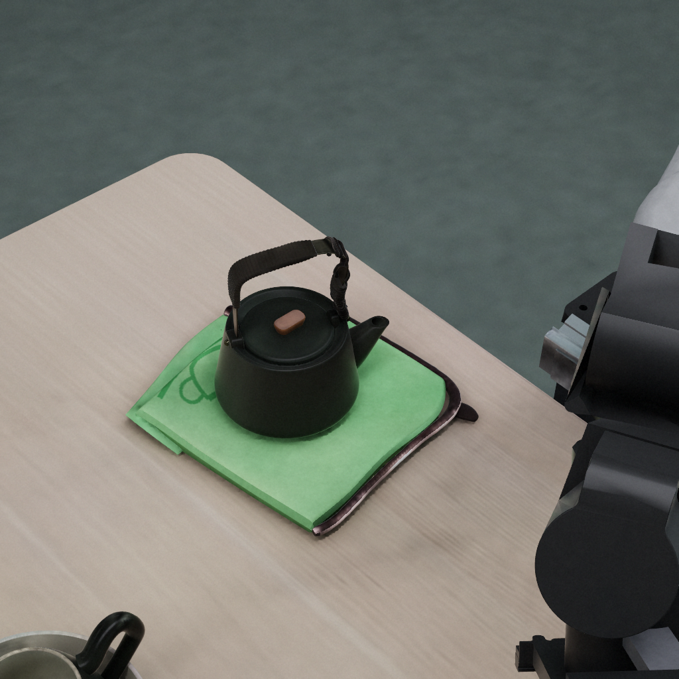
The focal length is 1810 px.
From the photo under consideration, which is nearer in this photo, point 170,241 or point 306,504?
point 306,504

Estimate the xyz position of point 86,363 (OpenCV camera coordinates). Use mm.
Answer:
(-172, 16, 1232)

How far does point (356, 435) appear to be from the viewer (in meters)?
1.178

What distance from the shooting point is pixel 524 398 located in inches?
48.49

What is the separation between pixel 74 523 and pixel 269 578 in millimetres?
128

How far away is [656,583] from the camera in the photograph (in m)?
0.709

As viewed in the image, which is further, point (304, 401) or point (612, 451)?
point (304, 401)

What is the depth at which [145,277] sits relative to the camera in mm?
1301

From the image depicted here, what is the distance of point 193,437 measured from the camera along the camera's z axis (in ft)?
3.827

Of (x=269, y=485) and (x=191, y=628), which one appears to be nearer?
(x=191, y=628)

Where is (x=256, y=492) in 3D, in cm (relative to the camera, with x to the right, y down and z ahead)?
(-5.2, 9.6, 114.0)

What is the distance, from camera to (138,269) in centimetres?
130.7

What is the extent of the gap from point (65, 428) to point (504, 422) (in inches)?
11.46

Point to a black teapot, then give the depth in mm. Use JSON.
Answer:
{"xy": [313, 392], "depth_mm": 1145}

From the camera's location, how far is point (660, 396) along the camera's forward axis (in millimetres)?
765

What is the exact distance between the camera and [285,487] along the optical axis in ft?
3.740

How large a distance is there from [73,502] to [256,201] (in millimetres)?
329

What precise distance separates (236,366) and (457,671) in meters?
0.239
